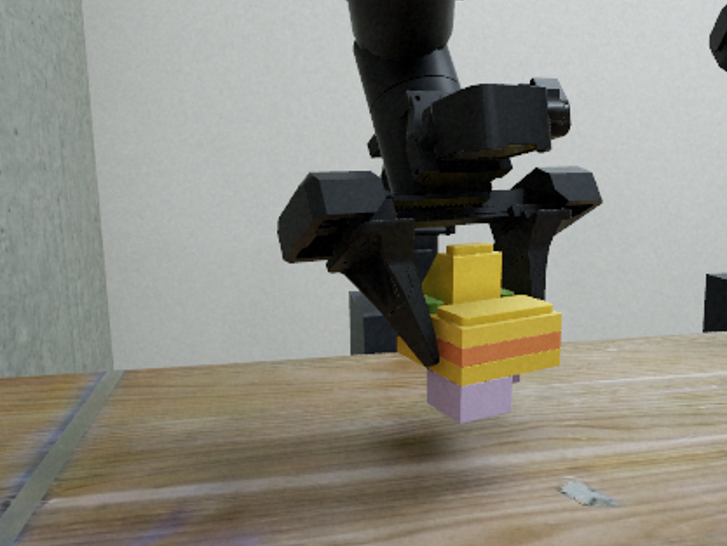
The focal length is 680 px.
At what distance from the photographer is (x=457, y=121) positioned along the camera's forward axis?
329 mm

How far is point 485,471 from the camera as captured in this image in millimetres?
361

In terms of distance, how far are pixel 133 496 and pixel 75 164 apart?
1.024m

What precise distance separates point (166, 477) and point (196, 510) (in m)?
0.044

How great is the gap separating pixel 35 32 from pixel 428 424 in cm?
95.9

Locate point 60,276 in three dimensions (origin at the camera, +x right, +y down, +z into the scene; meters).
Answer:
(-0.484, 0.005, 1.142)

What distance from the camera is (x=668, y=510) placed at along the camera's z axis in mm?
314

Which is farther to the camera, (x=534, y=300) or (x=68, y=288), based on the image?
(x=68, y=288)

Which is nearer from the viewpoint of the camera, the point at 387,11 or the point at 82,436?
the point at 387,11

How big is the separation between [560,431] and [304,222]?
8.05 inches

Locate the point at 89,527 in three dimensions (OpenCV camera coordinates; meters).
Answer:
(-0.124, 0.116, 0.324)

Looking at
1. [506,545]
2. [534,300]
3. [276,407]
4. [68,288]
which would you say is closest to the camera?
[506,545]

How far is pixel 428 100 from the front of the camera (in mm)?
371

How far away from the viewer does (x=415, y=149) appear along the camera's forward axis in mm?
358

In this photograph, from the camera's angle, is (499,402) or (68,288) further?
(68,288)

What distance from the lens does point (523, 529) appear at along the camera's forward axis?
0.997 feet

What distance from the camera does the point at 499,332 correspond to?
0.336 m

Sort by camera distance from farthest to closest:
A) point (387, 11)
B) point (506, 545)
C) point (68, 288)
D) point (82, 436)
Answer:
point (68, 288)
point (82, 436)
point (387, 11)
point (506, 545)

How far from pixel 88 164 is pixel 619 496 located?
1.224 metres

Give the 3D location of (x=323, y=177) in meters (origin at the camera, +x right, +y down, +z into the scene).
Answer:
(-0.019, -0.046, 0.332)

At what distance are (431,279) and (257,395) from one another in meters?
0.180

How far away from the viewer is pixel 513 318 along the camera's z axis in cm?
34.2

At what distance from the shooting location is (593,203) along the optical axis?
399 millimetres
